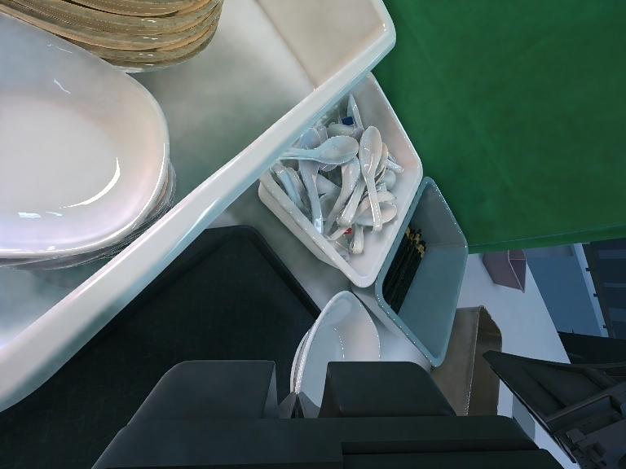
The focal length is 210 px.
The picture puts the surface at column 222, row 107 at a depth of 0.295 meters.
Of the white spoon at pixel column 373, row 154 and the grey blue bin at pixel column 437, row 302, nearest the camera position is the white spoon.
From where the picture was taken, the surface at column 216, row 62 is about 0.298 meters away.
